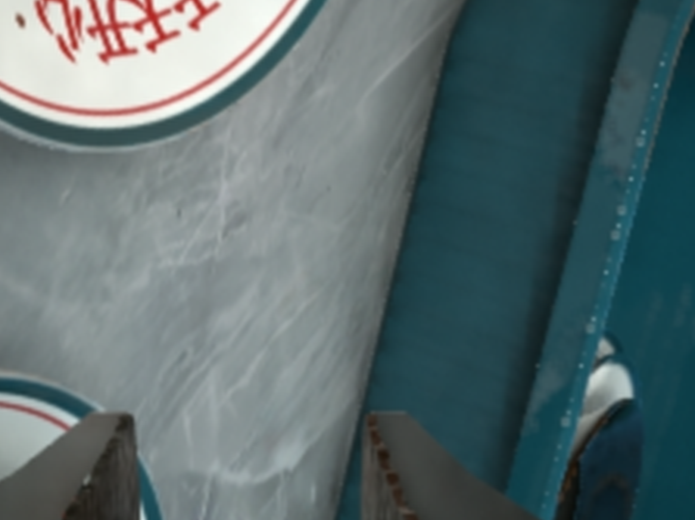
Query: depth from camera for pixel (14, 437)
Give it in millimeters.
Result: The camera is 266 millimeters from pixel (14, 437).
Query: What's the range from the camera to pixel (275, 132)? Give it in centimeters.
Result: Maybe 35.0 centimeters.
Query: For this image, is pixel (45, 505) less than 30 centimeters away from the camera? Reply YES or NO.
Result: YES
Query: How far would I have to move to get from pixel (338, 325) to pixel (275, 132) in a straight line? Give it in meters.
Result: Best guess: 0.080 meters.
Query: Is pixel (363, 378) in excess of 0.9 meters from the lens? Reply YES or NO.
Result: NO
